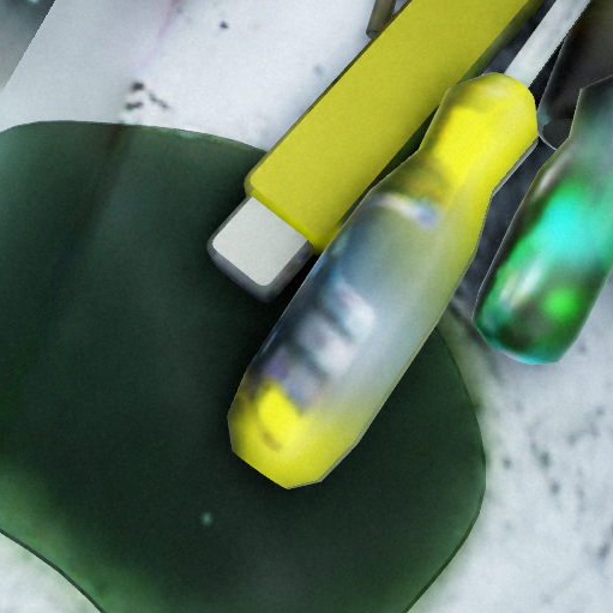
Tell me how far into the scene the box cutter near (x=408, y=76) sits, measured from the camera. Tell me briefly.
Depth: 19.2 centimetres.
I need the actual distance from the box cutter near (x=408, y=76) to the yellow handled screwdriver near (x=420, y=234), not the on-screen one. Answer in a sentence.
I get 5.0 centimetres.
What's the distance between the spot at pixel (x=118, y=516) and the green handled screwdriver near (x=524, y=286)? Tell me briefly.
Estimated: 10.2 centimetres.
What's the distance to the green handled screwdriver near (x=524, y=286) from the camera position? Tell me briefly.
About 16.8 centimetres from the camera.
